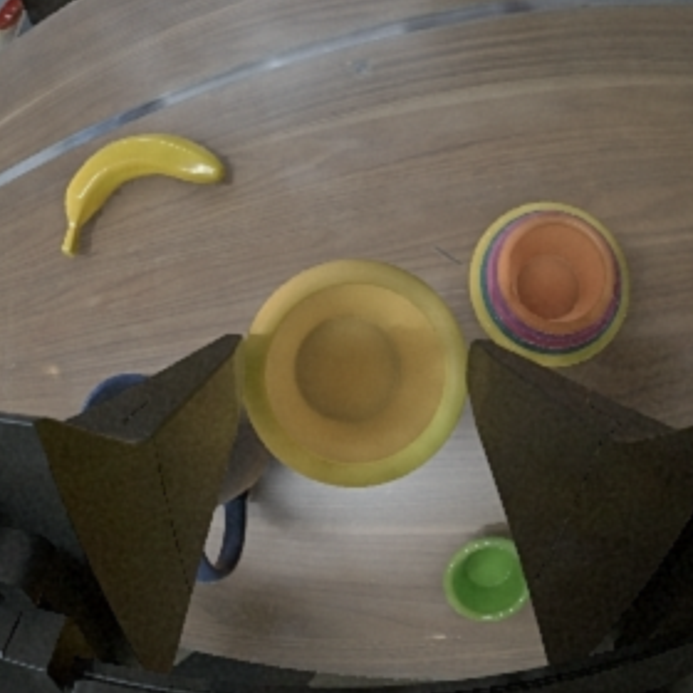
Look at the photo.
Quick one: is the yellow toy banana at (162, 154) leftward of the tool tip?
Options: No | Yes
Yes
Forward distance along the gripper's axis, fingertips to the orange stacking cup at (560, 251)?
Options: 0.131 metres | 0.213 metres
0.131 metres
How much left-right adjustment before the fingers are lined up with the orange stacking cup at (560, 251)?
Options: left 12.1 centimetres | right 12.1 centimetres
right 12.1 centimetres
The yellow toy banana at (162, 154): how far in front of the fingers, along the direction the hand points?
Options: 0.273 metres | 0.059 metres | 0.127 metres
0.273 metres
